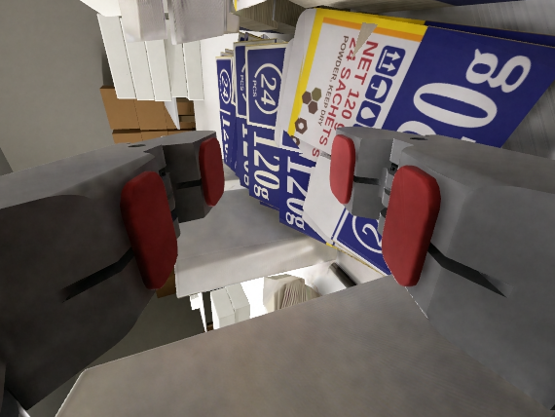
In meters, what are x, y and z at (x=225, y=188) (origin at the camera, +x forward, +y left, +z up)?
(0.376, 0.081, 0.030)

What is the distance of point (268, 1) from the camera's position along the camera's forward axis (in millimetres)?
209

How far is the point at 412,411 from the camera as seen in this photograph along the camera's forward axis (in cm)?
7.3

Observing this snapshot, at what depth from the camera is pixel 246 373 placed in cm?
9.8

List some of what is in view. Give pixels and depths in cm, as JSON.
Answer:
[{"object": "flat carton", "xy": [292, 113], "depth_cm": 23.3}]

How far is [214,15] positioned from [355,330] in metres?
0.246

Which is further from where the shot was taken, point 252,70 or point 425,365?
point 252,70

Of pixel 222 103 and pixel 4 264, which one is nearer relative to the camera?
pixel 4 264

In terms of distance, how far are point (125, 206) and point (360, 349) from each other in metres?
0.107

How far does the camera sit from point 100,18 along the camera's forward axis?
73.2 centimetres

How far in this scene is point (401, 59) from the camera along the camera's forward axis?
6.44 inches

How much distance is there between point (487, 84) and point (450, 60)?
0.95 inches

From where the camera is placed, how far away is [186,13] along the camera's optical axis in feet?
0.634

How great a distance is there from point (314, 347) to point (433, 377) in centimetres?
4.6

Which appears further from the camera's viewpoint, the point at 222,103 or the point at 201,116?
the point at 201,116

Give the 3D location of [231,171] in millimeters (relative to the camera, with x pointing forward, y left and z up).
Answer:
(493, 94, 73)

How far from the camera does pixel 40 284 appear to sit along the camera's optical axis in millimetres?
42

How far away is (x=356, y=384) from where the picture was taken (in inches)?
3.38
